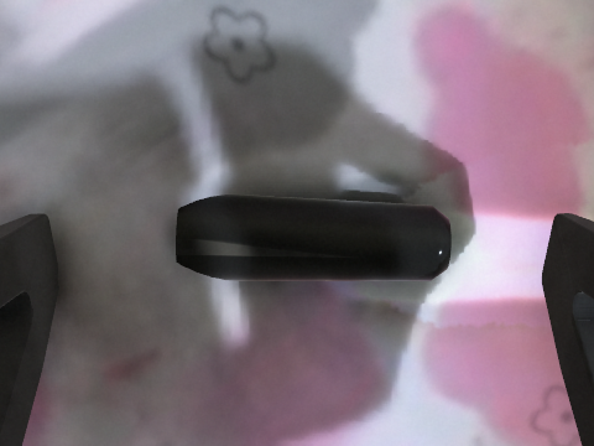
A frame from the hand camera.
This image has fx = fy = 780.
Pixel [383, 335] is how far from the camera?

15.8 centimeters

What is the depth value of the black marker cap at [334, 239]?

14.0 centimeters

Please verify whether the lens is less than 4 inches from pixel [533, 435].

No

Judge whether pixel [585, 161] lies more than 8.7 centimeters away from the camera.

Yes

